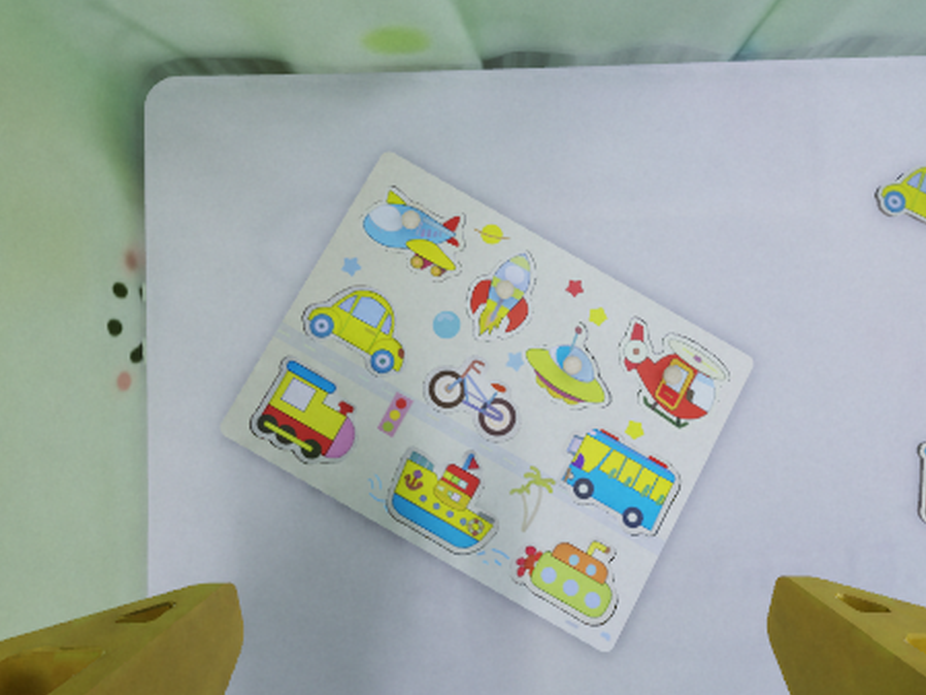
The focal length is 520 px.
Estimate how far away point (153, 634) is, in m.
0.070
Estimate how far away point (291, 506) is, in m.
0.349
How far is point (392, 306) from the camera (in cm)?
36.1
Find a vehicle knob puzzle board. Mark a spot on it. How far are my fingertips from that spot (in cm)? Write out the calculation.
Where the fingertips would meet: at (508, 602), depth ~ 9.2 cm
Vehicle knob puzzle board: at (473, 434), depth ~ 35.2 cm
Forward = object depth - fingertip depth = 35.2 - 9.2 = 26.0 cm
Right of the fingertips ~ -2.9 cm
Down from the fingertips ~ 1.8 cm
Straight-line distance = sqrt(forward**2 + right**2 + down**2) = sqrt(26.0**2 + (-2.9)**2 + 1.8**2) = 26.2 cm
